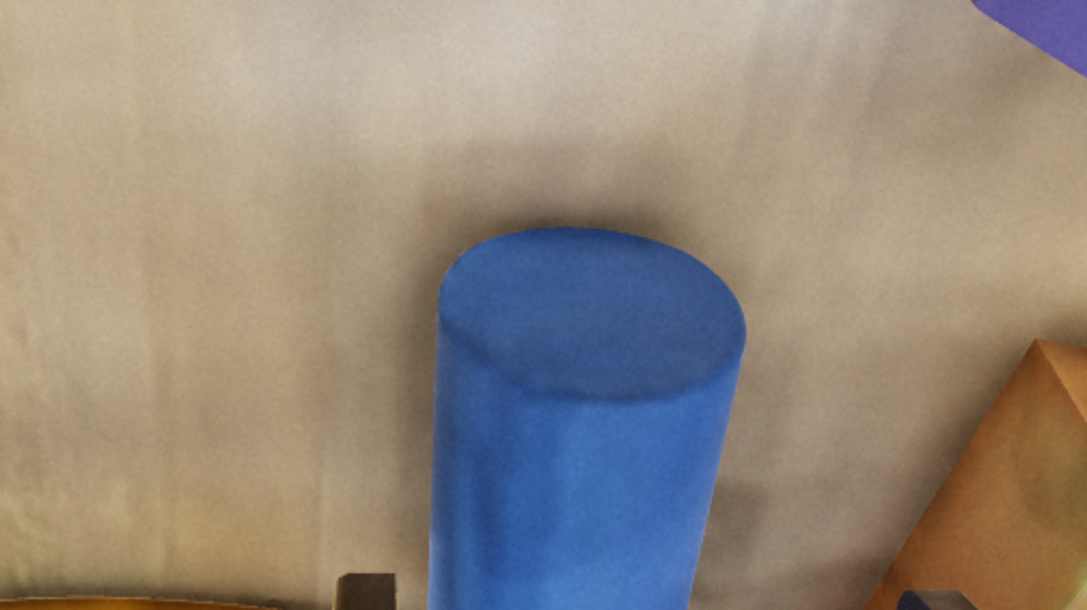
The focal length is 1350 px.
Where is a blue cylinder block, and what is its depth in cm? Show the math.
Pixel: (555, 326)
Opposite edges: (431, 501), (709, 511)
Size in the image = sqrt((709 - 431)^2 + (511 - 501)^2) = 278 px
Physical size: about 3.7 cm
Distance = focal length * physical size / size in the image = 1350 * 3.7 / 278 = 18.0 cm
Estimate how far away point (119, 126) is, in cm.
17.6
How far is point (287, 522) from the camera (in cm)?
22.1
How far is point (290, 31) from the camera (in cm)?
16.7
